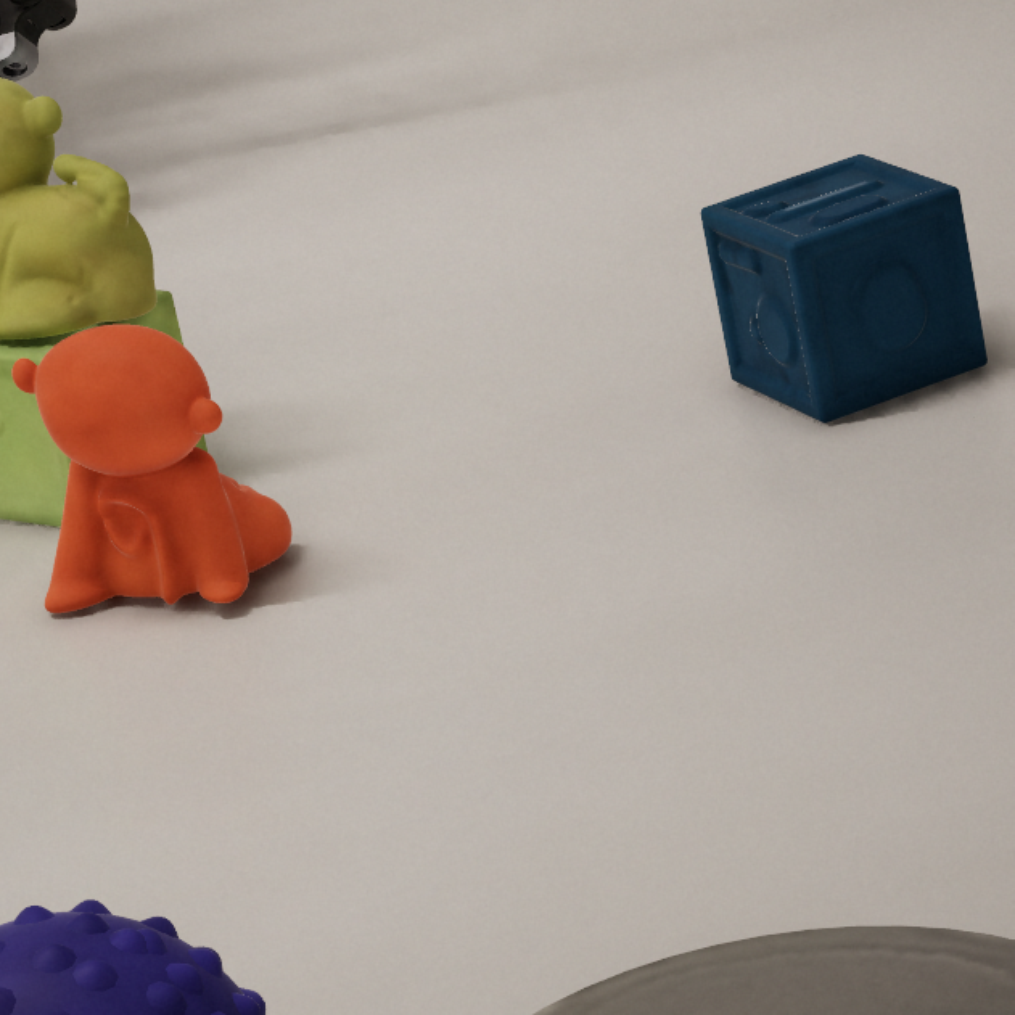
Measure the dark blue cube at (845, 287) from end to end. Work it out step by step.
Physical size ~ 7.5 cm
Edges: (719, 311), (971, 264)
Apparent size = sqrt((971 - 719)**2 + (311 - 264)**2) = 256 px
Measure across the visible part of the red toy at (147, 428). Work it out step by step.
Physical size ~ 7.7 cm
Edges: (133, 325), (173, 603)
Apparent size = sqrt((173 - 133)**2 + (603 - 325)**2) = 281 px
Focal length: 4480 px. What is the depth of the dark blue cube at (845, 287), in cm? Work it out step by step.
Depth = focal length * physical size / apparent size = 4480 * 7.5 / 256 = 131.2 cm
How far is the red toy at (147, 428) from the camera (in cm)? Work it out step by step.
Depth = focal length * physical size / apparent size = 4480 * 7.7 / 281 = 122.8 cm
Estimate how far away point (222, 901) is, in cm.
103.9
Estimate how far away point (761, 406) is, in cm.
126.5
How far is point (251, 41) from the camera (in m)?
1.766
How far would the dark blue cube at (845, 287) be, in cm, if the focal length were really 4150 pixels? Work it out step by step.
Depth = focal length * physical size / apparent size = 4150 * 7.5 / 256 = 121.6 cm
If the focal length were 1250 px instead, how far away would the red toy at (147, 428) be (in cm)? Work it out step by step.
Depth = focal length * physical size / apparent size = 1250 * 7.7 / 281 = 34.3 cm
